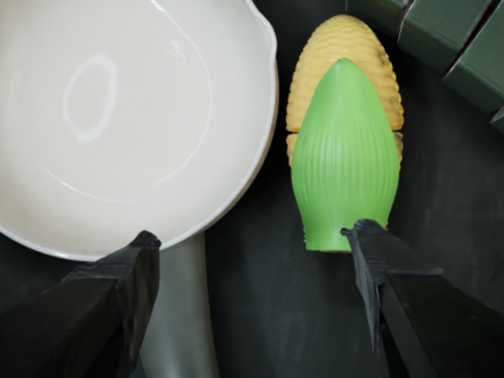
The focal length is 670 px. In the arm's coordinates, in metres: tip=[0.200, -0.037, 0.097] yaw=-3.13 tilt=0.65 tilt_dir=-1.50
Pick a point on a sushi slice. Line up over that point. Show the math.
Sushi slice: at (492, 62)
Spot straight below the gripper: (281, 229)
Offset right in the picture ≈ 0.070 m
Offset up in the picture ≈ 0.053 m
Picture right, in the arm's axes = (cos(yaw), sin(yaw)) = (cos(-3.13), sin(-3.13)) = (-1.000, -0.012)
Picture up, in the arm's axes = (-sin(yaw), cos(yaw)) = (0.012, -1.000)
Move = offset right × picture right + offset up × picture up = 0.070 × (-1.000, -0.012) + 0.053 × (0.012, -1.000) = (-0.069, -0.054) m
New position = tip + move = (0.200, -0.037) + (-0.069, -0.054) = (0.131, -0.091) m
Distance to move = √((-0.069)² + (-0.054)²) = 0.088 m
Lined up to begin with (within 0.02 m)? 0.088 ≥ 0.02, so no
